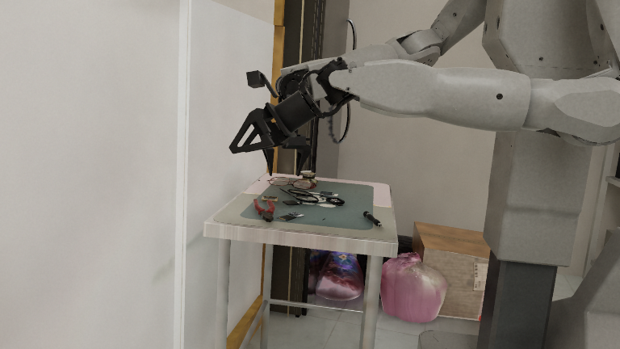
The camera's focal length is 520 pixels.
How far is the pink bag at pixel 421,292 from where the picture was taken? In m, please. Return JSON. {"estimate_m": 2.05}
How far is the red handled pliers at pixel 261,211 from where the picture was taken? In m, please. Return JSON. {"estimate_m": 1.22}
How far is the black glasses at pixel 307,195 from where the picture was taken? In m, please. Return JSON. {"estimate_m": 1.41}
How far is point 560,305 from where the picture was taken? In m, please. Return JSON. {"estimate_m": 1.28}
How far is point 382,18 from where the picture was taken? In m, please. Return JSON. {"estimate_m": 2.69}
